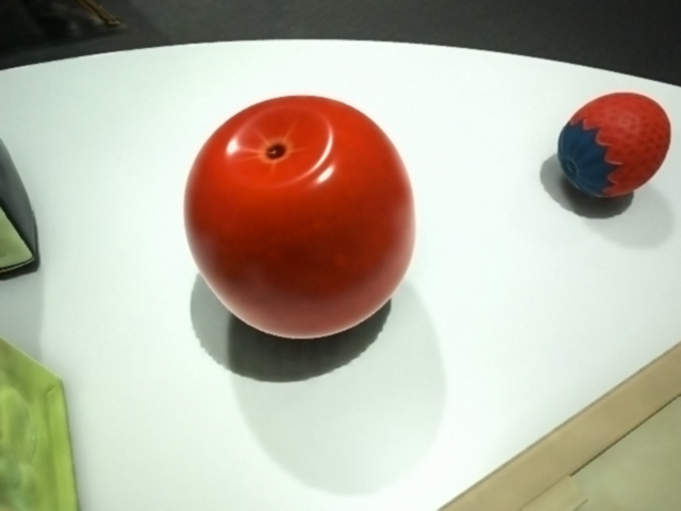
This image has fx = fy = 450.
1. Can you tell how far the small red fruit at (601,136) is from the camera? Measure in cm. A rough figure will do. Return JSON.
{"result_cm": 19}
2. Estimate how far the small red fruit at (601,136) lies from the big red tomato at (279,190) in the physical scene. Measure in cm. A rough figure will do. Return JSON.
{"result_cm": 15}
3. If you measured from the camera, how much farther would the spot at (544,365) be than the big red tomato at (279,190)? Measure in cm. A rough figure will do. Return JSON.
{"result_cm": 5}
4. Quick one: depth of the spot at (180,101)? Measure in cm. A rough figure will do. Return JSON.
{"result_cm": 26}
5. Q: distance between the spot at (544,365) and the spot at (167,407)? Measure in cm. A rough figure will do. Return JSON.
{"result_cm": 14}
6. Which sits closer to the camera, the spot at (170,65) or the spot at (167,407), in this frame? Return JSON.
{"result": "spot at (167,407)"}
